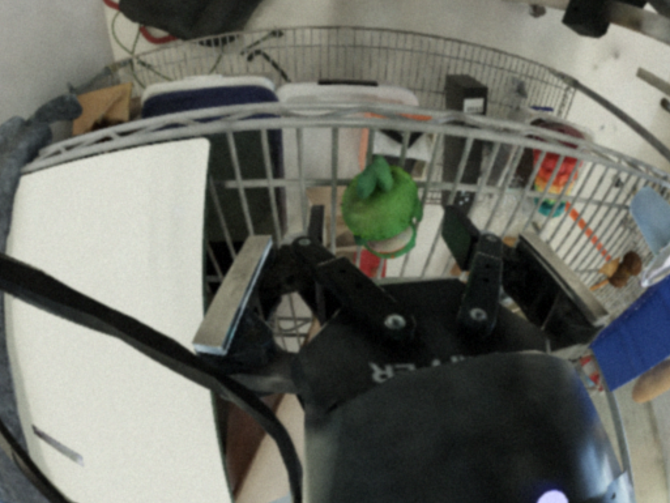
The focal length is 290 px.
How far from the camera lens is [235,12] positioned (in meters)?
0.508

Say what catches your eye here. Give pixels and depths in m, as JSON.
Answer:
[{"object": "green plush toy", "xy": [392, 203], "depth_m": 0.154}]

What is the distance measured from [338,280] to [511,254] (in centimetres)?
8.5

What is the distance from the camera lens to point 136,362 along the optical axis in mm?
134

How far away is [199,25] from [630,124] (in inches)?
42.76

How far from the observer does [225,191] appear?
24.96 inches

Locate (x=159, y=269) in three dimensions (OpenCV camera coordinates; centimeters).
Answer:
(-9.4, 1.0, 13.8)

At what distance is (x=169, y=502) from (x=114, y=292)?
0.499ft

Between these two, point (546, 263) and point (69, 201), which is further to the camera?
point (69, 201)

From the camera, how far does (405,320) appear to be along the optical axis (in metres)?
0.078

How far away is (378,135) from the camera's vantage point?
0.536 meters

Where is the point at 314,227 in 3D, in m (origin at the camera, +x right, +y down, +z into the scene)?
(-0.010, -0.011, 0.137)

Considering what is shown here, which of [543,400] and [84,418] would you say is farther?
[84,418]

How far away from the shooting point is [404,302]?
0.092 metres

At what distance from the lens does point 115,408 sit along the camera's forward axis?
5.15 inches

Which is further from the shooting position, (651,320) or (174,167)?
(651,320)

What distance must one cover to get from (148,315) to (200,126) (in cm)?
10.8

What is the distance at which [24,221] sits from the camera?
0.135m
